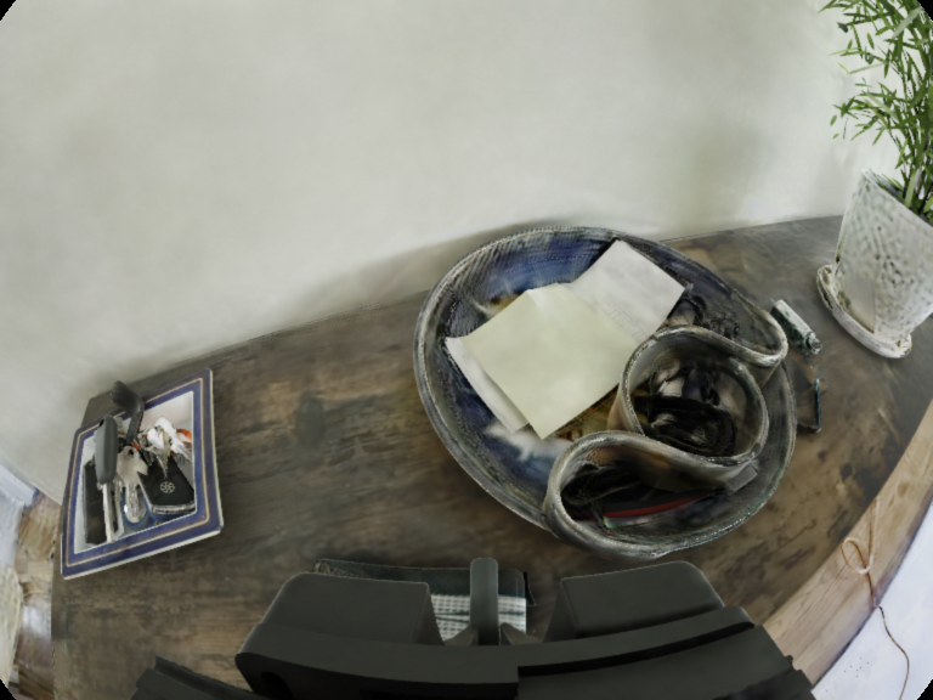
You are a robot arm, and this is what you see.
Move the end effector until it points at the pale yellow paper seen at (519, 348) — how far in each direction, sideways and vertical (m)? 0.023 metres right and 0.085 metres up
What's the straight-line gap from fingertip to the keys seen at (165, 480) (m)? 0.227 metres
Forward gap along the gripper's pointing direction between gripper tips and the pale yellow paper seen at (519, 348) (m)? 0.161 metres
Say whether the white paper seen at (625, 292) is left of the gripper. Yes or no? no
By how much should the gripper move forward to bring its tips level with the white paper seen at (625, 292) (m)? 0.210 metres
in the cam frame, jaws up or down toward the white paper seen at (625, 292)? up
